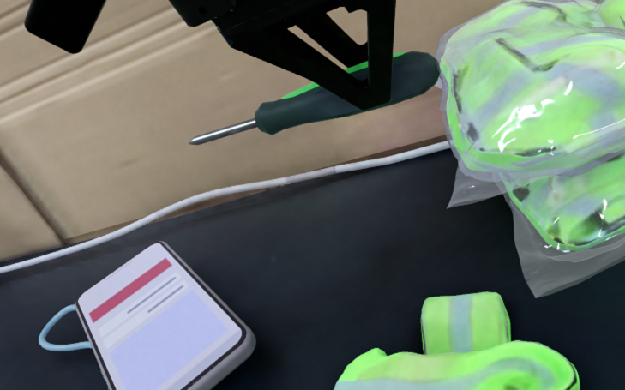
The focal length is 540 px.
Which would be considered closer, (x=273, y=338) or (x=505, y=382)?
(x=505, y=382)

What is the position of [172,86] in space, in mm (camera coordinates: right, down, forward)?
(-121, -94, 466)

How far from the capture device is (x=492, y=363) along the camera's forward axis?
0.217 metres

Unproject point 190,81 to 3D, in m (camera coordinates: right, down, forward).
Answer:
(-0.104, -0.098, 0.460)

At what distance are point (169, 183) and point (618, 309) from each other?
392 mm

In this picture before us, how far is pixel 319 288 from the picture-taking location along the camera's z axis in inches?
13.46

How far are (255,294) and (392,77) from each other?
188mm

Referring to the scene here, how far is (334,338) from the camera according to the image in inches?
11.89

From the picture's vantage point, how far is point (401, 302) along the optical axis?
0.303 m

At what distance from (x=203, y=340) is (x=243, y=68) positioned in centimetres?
24.1

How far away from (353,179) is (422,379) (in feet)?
0.739

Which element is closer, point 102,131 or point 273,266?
point 273,266

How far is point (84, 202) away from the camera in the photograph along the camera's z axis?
0.550 meters

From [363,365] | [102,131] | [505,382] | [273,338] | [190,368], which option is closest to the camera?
[505,382]

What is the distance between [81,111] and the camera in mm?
495

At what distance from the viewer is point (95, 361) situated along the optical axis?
37.7cm

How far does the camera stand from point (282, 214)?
0.434m
